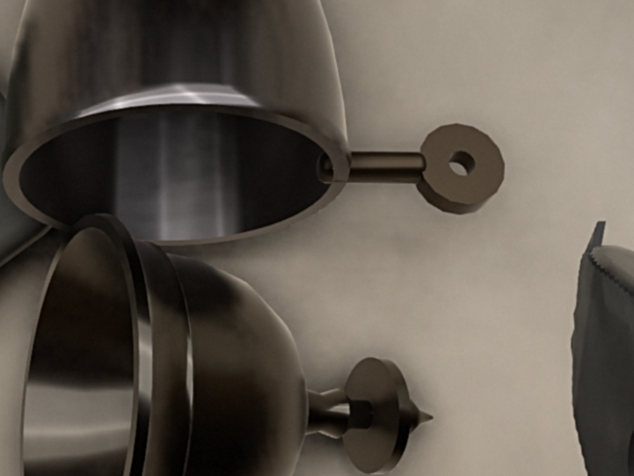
in-plane offset from the gripper's centerline to the dark metallic cup @ <156, 398>: left: 0.007m, down: 0.032m
claw tip to the dark pointed metal cup @ <234, 46> distance: 0.050m
